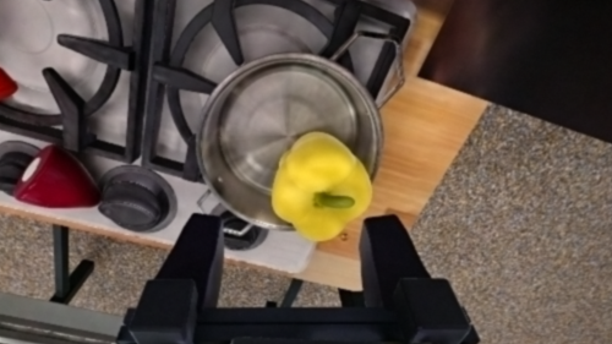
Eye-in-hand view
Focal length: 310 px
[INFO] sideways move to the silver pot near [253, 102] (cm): 1.9 to the left
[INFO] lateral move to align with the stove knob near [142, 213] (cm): 10.1 to the left
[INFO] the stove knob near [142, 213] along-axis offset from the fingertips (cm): 7.1
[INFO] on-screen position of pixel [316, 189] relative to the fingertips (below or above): above
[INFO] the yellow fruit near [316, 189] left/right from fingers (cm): 1.3 to the right
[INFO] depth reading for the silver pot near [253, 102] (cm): 18.1
